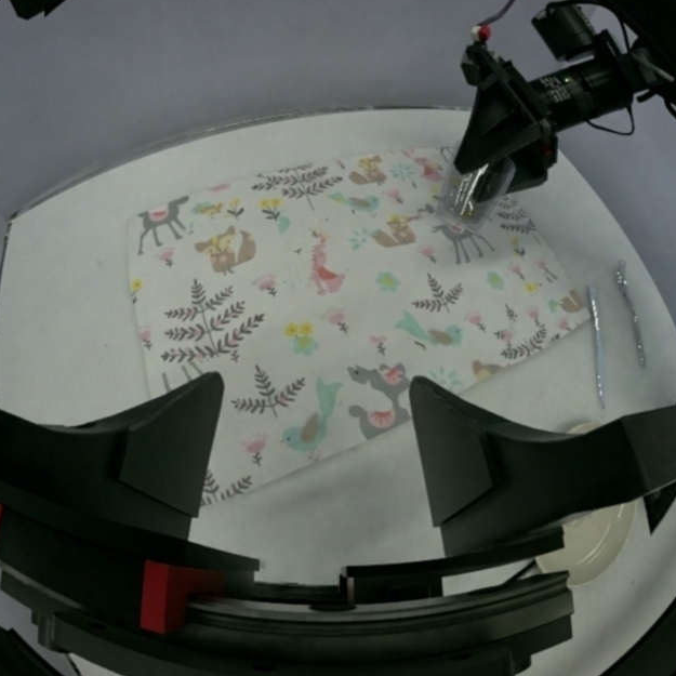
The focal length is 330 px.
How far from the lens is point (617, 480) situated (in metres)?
0.04

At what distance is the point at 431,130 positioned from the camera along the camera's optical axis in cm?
49.3

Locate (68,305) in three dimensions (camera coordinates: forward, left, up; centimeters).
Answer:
(30.6, 32.2, 3.9)

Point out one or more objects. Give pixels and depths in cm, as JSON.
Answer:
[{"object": "silver table knife", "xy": [601, 362], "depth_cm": 36.2}, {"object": "clear drinking glass", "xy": [465, 213], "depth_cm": 25.3}]

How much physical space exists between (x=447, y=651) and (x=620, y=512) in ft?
1.56

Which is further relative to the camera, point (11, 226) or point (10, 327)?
point (11, 226)

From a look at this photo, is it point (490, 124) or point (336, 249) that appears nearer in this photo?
point (490, 124)

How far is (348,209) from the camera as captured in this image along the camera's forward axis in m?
0.39

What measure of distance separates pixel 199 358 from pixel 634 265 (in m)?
0.75

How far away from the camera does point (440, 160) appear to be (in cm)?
45.9

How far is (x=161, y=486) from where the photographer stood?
8.6 cm

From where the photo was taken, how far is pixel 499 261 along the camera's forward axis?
0.40 m

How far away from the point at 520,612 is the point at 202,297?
0.35 meters

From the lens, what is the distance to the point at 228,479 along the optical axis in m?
0.27

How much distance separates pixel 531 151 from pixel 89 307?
0.51 metres

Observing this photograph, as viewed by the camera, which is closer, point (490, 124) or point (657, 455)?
point (657, 455)

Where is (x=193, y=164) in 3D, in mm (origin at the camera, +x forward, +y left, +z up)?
(401, 207, 247)

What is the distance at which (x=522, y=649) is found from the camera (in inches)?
0.87
